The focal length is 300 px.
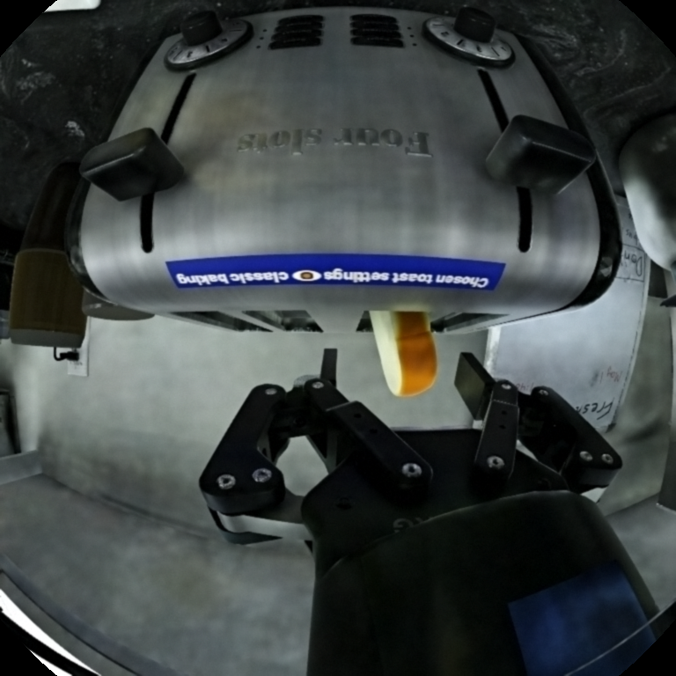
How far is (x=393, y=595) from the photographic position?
33 millimetres

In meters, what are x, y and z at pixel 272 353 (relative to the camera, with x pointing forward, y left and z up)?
(0.399, 0.088, -0.021)

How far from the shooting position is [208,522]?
0.387 m

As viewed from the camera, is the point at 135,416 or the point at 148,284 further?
the point at 135,416

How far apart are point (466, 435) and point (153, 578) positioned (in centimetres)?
42.8

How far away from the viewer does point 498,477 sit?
69 mm

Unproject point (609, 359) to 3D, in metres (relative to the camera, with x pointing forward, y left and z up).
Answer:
(0.308, -0.386, -0.031)

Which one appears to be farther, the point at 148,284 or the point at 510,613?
the point at 148,284

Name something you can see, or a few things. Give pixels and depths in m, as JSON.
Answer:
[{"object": "silver toaster", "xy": [294, 227], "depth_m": 0.095}, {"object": "bread slice", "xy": [408, 344], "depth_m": 0.161}]

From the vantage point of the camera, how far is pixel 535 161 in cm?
6.8

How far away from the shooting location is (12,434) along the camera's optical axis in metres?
0.414

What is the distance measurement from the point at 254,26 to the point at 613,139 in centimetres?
33.0

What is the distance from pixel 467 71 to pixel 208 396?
0.446 meters

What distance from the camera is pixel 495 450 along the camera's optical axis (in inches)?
3.08

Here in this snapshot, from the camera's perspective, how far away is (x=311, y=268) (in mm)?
104

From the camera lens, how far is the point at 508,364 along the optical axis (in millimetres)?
323

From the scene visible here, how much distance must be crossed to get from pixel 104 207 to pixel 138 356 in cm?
40.3

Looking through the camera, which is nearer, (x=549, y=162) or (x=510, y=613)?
(x=510, y=613)
